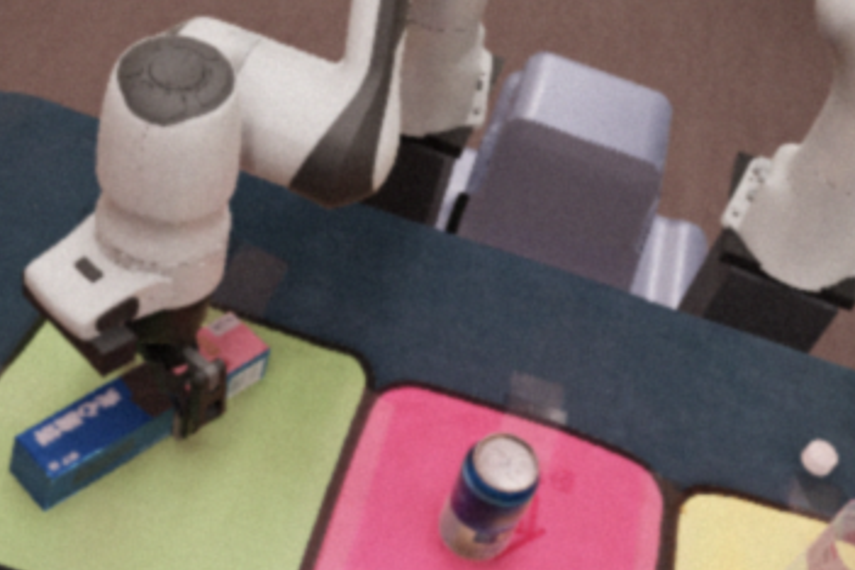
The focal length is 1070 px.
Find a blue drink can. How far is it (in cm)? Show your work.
Pixel: (495, 464)
Opposite edges: (454, 479), (523, 514)
Size in pixels = sqrt((523 - 454)^2 + (514 - 479)^2) = 77 px
Physical size ≈ 6.2 cm
Depth = focal length * physical size / size in pixels = 1070 * 6.2 / 77 = 86.2 cm
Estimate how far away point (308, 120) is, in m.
0.73
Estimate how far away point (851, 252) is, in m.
1.26
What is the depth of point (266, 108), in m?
0.73
